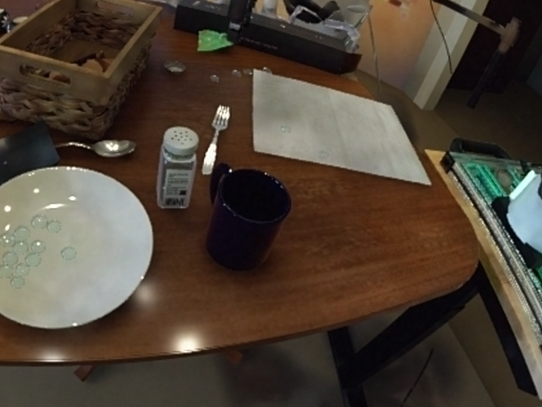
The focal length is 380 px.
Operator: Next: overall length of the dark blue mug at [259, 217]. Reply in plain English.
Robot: Best guess, 12.0 centimeters.
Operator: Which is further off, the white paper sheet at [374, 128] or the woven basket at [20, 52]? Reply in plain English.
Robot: Farther: the white paper sheet
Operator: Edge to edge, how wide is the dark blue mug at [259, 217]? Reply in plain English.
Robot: Best guess: 7.6 centimeters.
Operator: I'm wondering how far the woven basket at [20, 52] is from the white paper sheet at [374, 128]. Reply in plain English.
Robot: Close to 67.3 centimeters.
